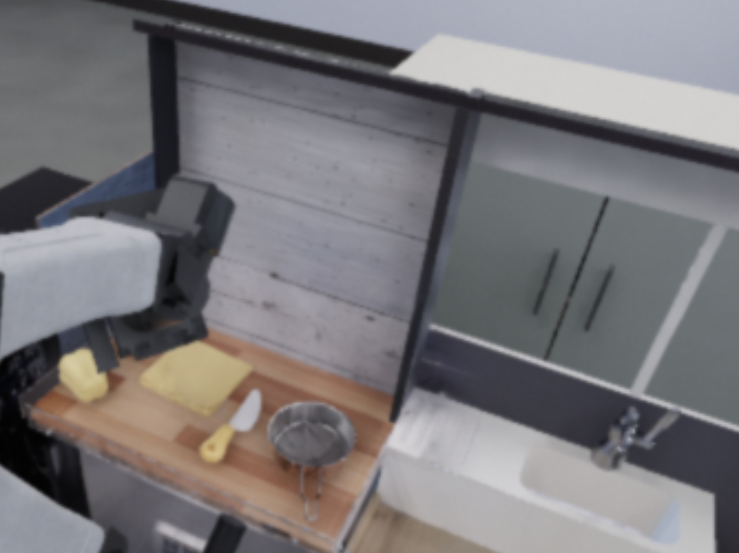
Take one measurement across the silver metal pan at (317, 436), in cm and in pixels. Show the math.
Actual size: about 9.1 cm
Edge pixels: (285, 470), (355, 433)
Size in pixels = sqrt((355 - 285)^2 + (470 - 433)^2) = 79 px
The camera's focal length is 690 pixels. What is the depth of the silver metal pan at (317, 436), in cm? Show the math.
Distance from the camera = focal length * actual size / size in pixels = 690 * 9.1 / 79 = 79.5 cm
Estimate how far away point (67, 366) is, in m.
0.82
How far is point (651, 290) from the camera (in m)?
1.24
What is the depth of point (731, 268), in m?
1.16
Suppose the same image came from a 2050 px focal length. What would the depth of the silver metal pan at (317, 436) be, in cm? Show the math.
Distance from the camera = focal length * actual size / size in pixels = 2050 * 9.1 / 79 = 236.1 cm
